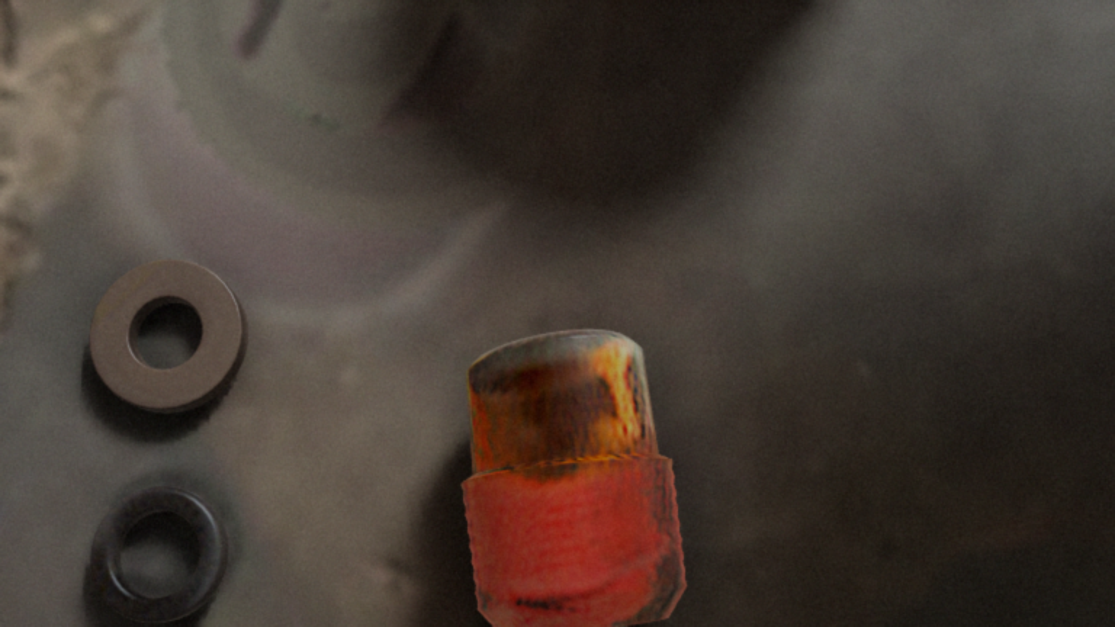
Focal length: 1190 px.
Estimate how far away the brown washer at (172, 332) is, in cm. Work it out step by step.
Physical size ≈ 2.5 cm
Edge pixels: (112, 393), (224, 280)
Size in the image = √((224 − 112)² + (393 − 280)²) = 159 px
Distance = focal length × physical size / size in the image = 1190 × 2.5 / 159 = 18.7 cm
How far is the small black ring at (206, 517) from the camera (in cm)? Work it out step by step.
Physical size ≈ 2.0 cm
Edge pixels: (159, 486), (159, 622)
Size in the image = 622 − 486 = 136 px
Distance = focal length × physical size / size in the image = 1190 × 2.0 / 136 = 17.5 cm
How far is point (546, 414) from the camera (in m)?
0.162
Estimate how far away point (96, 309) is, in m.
0.189
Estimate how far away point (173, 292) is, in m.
0.190
